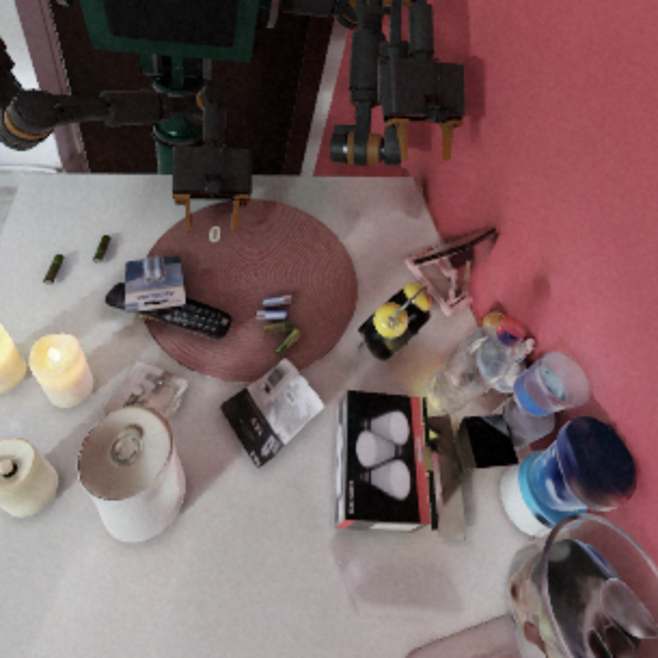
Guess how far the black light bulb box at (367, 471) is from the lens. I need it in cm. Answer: That's 65.5 cm.
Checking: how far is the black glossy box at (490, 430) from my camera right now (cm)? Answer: That's 70.5 cm.
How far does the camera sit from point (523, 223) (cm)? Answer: Point (523, 223) sits about 69.5 cm away.
